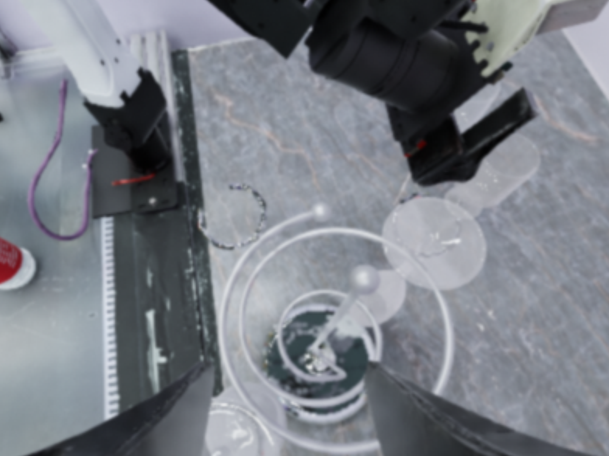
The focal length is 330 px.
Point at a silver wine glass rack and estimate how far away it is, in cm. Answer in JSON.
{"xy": [317, 385], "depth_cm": 39.9}
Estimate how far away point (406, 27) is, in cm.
19.8
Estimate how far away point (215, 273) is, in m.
0.476
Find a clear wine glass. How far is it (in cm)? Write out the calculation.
Pixel: (449, 255)
Endpoints: (394, 208), (432, 289)
Apparent size = √((432 − 394)² + (289 − 208)²) = 89 px
Actual size ≈ 6.2 cm
Depth = focal length × actual size ÷ apparent size = 330 × 6.2 ÷ 89 = 23.0 cm
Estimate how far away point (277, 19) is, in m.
0.211
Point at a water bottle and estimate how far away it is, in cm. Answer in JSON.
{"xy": [16, 266], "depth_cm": 44.0}
